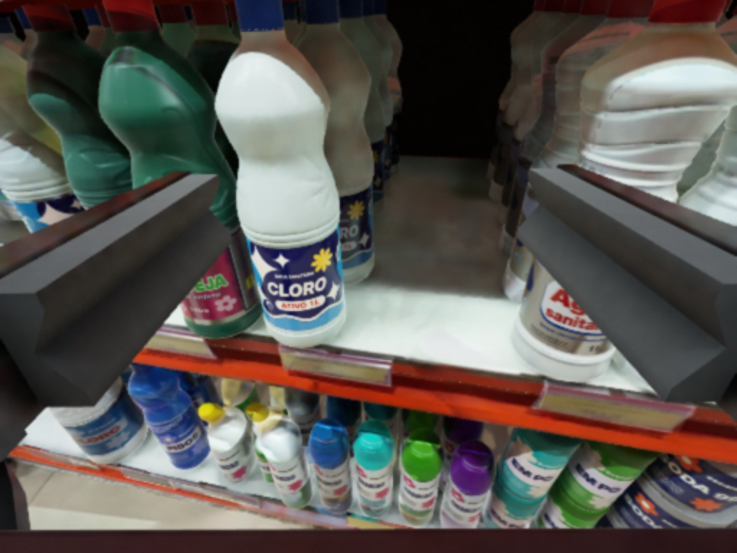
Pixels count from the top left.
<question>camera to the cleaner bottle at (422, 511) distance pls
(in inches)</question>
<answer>Around 20.5 in.</answer>
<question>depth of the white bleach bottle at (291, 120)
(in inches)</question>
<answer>Around 8.9 in.</answer>
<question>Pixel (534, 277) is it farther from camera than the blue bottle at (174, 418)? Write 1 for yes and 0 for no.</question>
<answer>0</answer>
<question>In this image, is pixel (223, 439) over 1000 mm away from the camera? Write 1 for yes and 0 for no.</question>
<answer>0</answer>
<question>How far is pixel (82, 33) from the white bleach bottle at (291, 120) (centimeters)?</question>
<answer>Around 87.1 cm.</answer>
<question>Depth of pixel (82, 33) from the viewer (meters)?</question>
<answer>Around 0.770 m.</answer>
